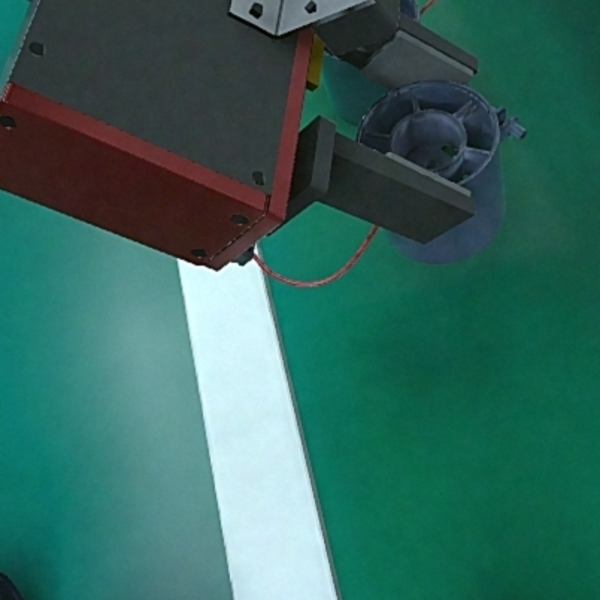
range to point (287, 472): 14.4 inches.
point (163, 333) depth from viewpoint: 16.3 inches.
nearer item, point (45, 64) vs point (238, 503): Point (45, 64).
